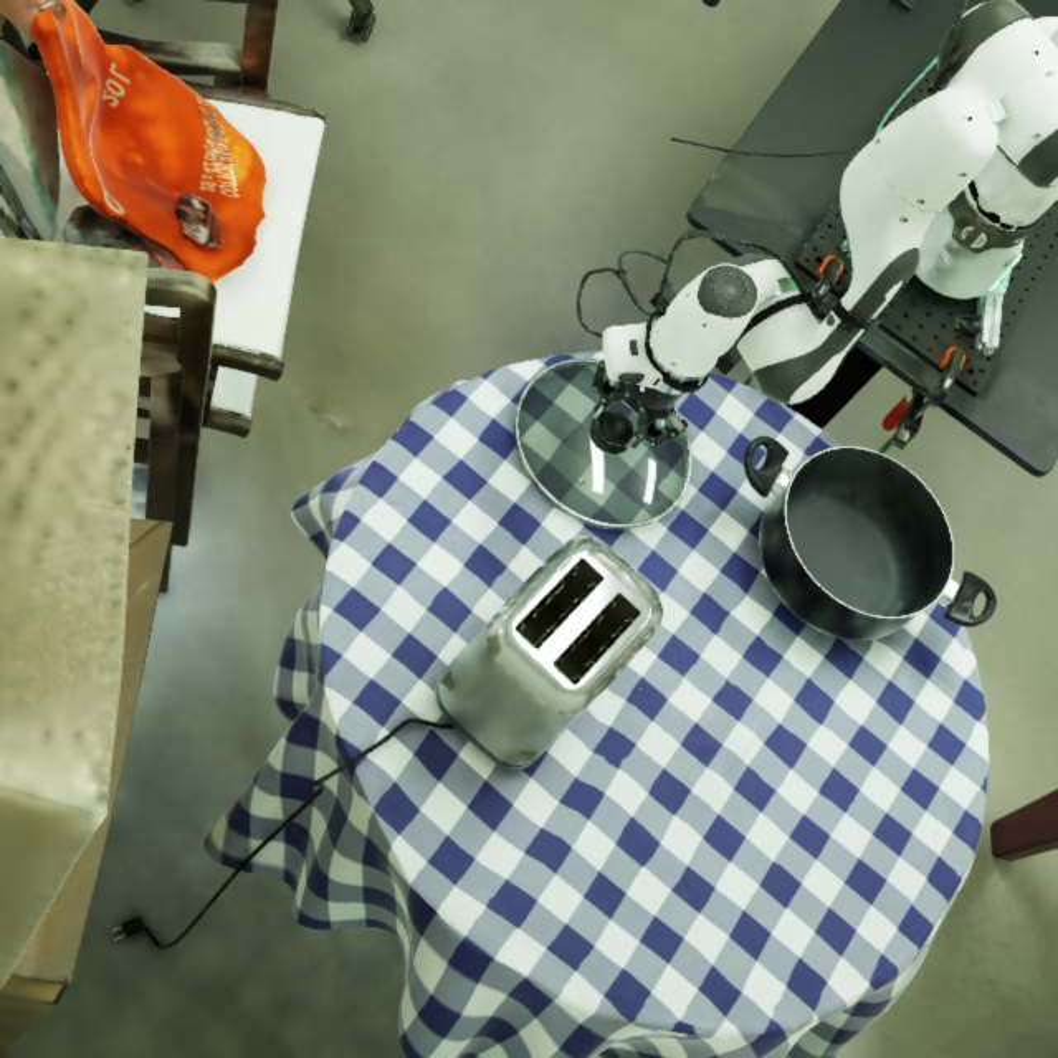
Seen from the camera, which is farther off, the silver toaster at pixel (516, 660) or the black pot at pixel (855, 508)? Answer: the black pot
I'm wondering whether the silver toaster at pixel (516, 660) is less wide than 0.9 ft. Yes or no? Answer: yes
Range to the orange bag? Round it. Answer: 9 ft
